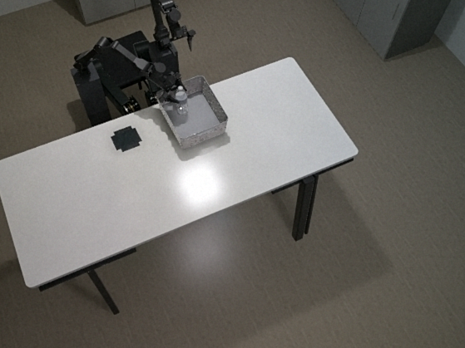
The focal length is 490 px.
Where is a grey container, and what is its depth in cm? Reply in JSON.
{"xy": [207, 121], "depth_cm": 274.4}
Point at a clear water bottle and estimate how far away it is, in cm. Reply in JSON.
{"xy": [182, 100], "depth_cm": 263.9}
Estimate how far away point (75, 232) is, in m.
2.446
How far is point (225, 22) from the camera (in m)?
4.232
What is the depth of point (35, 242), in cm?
242.2
